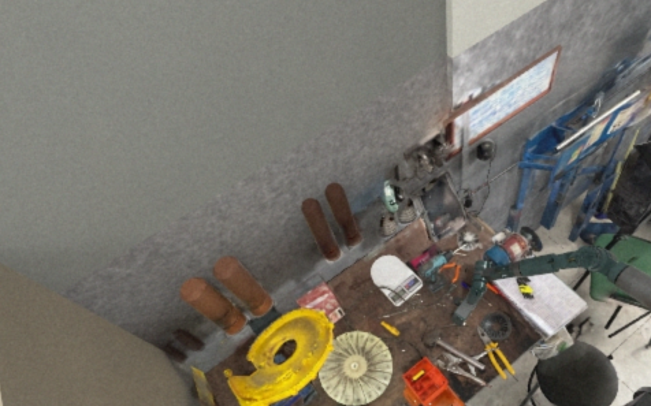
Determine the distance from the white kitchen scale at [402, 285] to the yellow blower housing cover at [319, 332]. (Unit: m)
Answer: 0.40 metres
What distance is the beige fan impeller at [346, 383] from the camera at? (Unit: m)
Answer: 1.39 metres
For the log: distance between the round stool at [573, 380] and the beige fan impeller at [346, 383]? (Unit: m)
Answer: 0.93 metres
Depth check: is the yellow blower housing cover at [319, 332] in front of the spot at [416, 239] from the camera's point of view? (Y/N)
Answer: Y
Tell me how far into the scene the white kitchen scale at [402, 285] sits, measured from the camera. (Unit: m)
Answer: 1.59 metres
